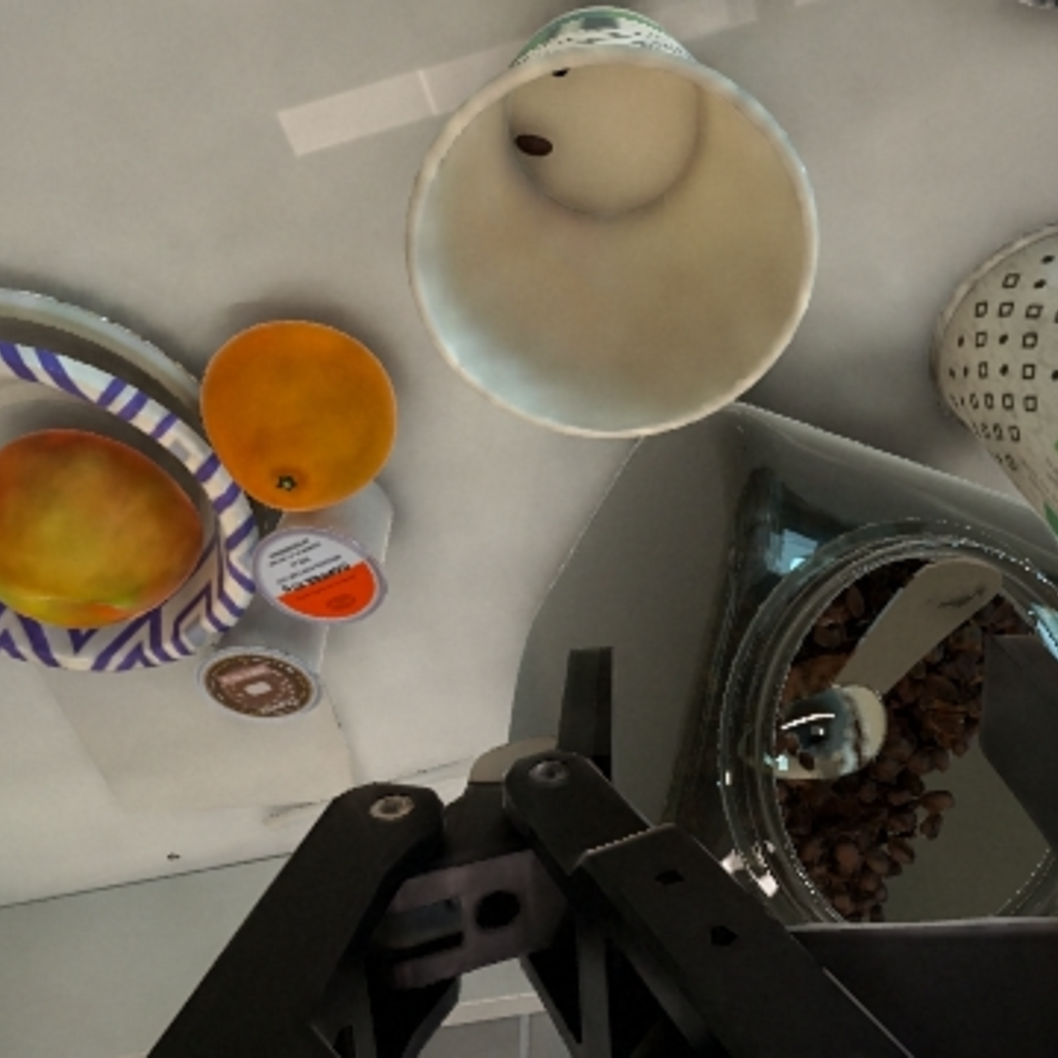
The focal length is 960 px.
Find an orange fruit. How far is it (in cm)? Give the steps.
Position in the image: (263, 424)
Edges: (202, 415), (396, 415)
Size in pixels = 396 - 202 = 194 px
Actual size ~ 6.1 cm
Depth = focal length * actual size / size in pixels = 960 * 6.1 / 194 = 30.2 cm
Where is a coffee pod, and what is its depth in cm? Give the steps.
Position in the image: (295, 571)
Edges: (259, 589), (387, 543)
Size in pixels = sqrt((387 - 259)**2 + (589 - 543)**2) = 136 px
Actual size ~ 5.0 cm
Depth = focal length * actual size / size in pixels = 960 * 5.0 / 136 = 35.3 cm
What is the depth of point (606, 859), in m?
0.093
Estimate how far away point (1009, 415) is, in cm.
30.3
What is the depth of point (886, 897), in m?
0.361
